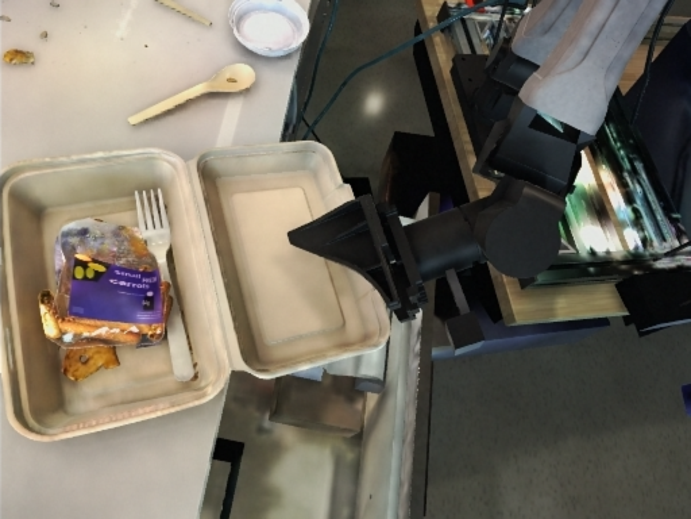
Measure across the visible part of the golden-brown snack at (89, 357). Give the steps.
True size ~ 2.2 cm
Opposite edges: (88, 347), (91, 374)
Size in the image = sqrt((91 - 88)**2 + (374 - 347)**2) = 27 px
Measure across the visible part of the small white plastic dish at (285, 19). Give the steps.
True size ~ 9.1 cm
Opposite edges: (232, 28), (309, 28)
Size in the image = 309 - 232 = 77 px
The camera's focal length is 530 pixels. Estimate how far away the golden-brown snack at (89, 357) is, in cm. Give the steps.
Depth = focal length * true size / size in the image = 530 * 2.2 / 27 = 43.2 cm
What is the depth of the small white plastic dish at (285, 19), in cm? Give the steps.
Depth = focal length * true size / size in the image = 530 * 9.1 / 77 = 62.6 cm
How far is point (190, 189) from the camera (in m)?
0.485
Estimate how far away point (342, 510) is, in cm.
85.4
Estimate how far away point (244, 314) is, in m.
0.476
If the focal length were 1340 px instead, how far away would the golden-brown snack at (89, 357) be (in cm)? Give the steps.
Depth = focal length * true size / size in the image = 1340 * 2.2 / 27 = 109.2 cm
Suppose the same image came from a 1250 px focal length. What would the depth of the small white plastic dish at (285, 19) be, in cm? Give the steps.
Depth = focal length * true size / size in the image = 1250 * 9.1 / 77 = 147.7 cm
